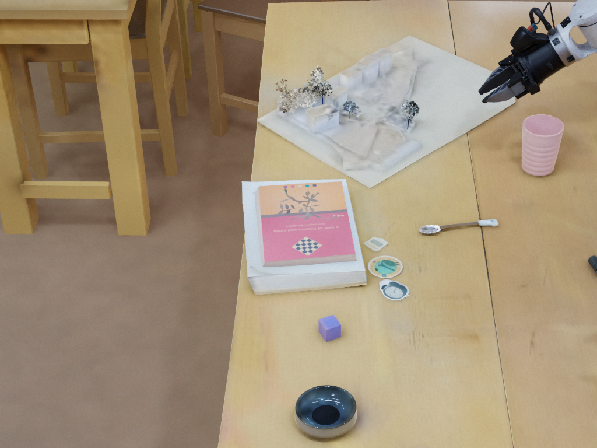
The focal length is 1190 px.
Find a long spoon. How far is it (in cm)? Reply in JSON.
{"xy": [491, 221], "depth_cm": 224.7}
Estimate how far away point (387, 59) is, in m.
2.666
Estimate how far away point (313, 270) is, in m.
2.102
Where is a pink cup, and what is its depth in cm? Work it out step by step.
Position in the image: (542, 151)
Opposite edges: (541, 176), (543, 114)
Apparent span = sqrt((543 - 541)**2 + (176 - 114)**2) = 62 px
Physical span ~ 12.2 cm
Depth = focal length * physical span / apparent span = 1190 * 12.2 / 62 = 234.2 cm
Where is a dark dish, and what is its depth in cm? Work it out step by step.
Position in the image: (319, 413)
Opposite edges: (295, 411), (356, 411)
Apparent span = 356 - 295 = 61 px
Physical span ~ 9.5 cm
Depth = focal length * physical span / apparent span = 1190 * 9.5 / 61 = 185.3 cm
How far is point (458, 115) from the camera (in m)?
2.555
